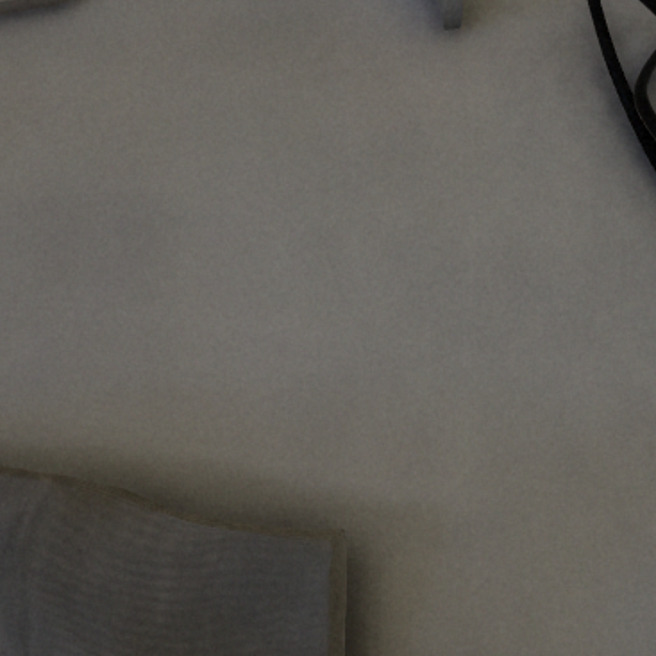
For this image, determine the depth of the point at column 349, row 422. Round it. 15 cm.
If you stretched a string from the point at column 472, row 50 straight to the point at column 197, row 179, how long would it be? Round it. Looks like 12 cm.
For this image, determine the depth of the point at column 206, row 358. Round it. About 17 cm.
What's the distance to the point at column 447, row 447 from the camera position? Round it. It's 15 cm away.
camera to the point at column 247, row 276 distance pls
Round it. Its depth is about 18 cm.
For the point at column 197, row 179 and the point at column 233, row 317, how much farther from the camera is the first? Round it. 3 cm, approximately.
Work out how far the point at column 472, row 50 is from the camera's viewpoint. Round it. It's 23 cm away.
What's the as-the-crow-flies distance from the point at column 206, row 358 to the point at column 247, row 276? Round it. The distance is about 3 cm.
